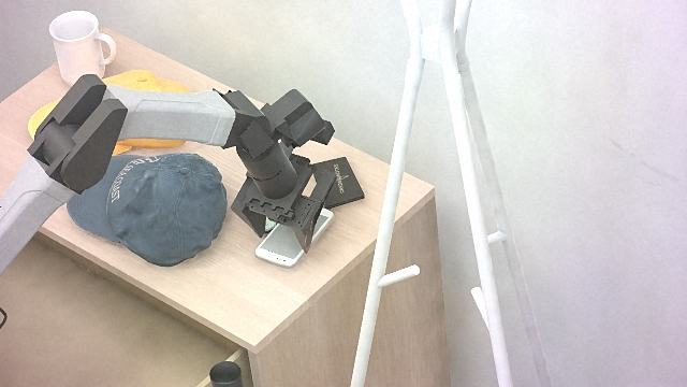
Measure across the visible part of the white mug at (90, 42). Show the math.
Real size ≈ 9.4 cm
Edge pixels: (56, 53), (111, 37)
Size in the image = sqrt((111 - 56)^2 + (53 - 37)^2) = 57 px
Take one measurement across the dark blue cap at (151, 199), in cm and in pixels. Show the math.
Real size ≈ 16.0 cm
Edge pixels: (127, 248), (176, 152)
Size in the image = sqrt((176 - 127)^2 + (248 - 152)^2) = 108 px
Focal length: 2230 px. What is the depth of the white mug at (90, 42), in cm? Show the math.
Depth = focal length * real size / size in the image = 2230 * 9.4 / 57 = 367.8 cm
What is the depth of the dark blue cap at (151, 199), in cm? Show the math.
Depth = focal length * real size / size in the image = 2230 * 16.0 / 108 = 330.4 cm
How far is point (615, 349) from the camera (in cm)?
334.8
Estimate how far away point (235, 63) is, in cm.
359.7
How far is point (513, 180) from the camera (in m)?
3.28
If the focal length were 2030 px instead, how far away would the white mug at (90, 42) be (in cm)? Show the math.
Depth = focal length * real size / size in the image = 2030 * 9.4 / 57 = 334.8 cm
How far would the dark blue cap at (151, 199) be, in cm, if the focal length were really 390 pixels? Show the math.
Depth = focal length * real size / size in the image = 390 * 16.0 / 108 = 57.8 cm
